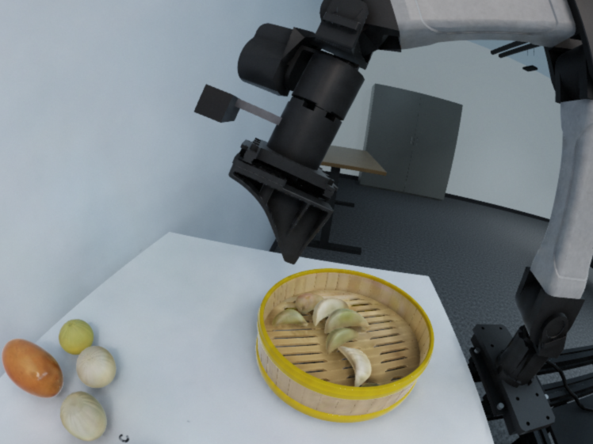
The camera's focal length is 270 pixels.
Input: I want to know how far the yellow-green round toy at (71, 337) is from the camera. Use inches. Answer in JSON.
Output: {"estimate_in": 8.8}
Input: Which one's nearer, the small green half-moon at (335, 335) or the garlic bulb at (80, 419)? Answer in JSON.
Output: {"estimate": "garlic bulb"}
Input: Tell me how far into the scene point (73, 222) sits, measured from the camera. Use inches. Answer in JSON.
Output: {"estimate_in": 12.1}
